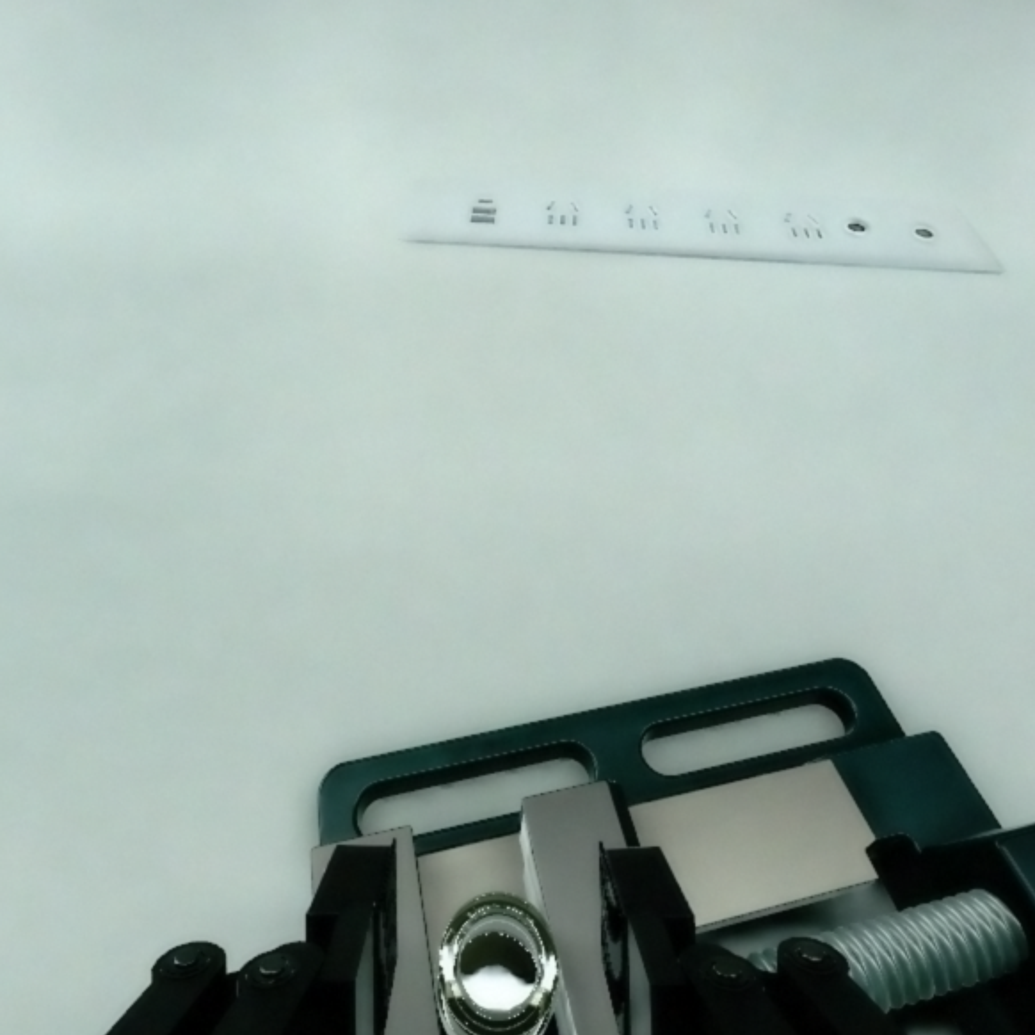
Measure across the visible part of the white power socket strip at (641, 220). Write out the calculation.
True span ≈ 30.2 cm
Opposite edges: (405, 207), (983, 239)
Span in pixels = √((983 - 405)² + (239 - 207)²) = 579 px
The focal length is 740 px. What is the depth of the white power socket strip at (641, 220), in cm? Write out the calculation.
Distance = focal length · true span / span in pixels = 740 · 30.2 / 579 = 38.6 cm
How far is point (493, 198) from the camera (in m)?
0.408
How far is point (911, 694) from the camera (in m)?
0.211
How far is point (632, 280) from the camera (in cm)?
35.7
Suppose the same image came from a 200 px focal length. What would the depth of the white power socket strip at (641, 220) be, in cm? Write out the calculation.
Distance = focal length · true span / span in pixels = 200 · 30.2 / 579 = 10.4 cm
